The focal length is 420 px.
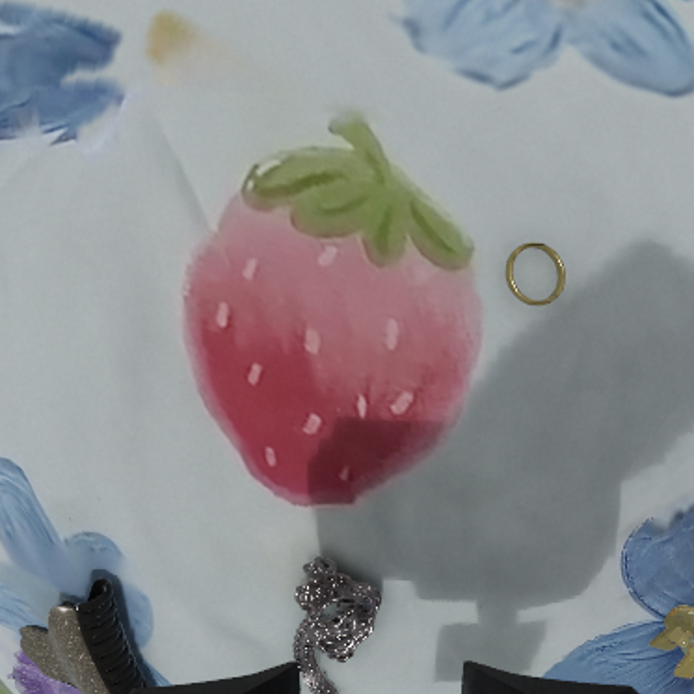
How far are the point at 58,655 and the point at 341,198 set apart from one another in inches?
9.51

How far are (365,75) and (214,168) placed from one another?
0.195ft

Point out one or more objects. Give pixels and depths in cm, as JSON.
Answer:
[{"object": "chain necklace", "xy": [363, 620], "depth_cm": 14.3}]

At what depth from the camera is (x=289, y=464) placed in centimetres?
14.4

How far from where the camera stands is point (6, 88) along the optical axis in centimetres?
14.3

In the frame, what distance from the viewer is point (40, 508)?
0.156 meters

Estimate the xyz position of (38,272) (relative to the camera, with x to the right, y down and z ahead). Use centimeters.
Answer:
(-14.2, -3.7, 15.7)

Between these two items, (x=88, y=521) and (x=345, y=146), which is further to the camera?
(x=88, y=521)

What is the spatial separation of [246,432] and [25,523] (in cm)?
14.0

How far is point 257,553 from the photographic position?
5.89 inches

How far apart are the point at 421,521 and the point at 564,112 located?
15.7 centimetres

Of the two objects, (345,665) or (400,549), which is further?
(345,665)

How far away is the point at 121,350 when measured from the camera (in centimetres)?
14.8

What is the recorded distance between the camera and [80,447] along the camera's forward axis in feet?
0.505

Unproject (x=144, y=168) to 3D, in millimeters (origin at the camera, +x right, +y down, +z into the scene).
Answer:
(-75, -67, 134)

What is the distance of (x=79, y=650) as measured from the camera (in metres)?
0.129

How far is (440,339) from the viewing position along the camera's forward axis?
0.131 m
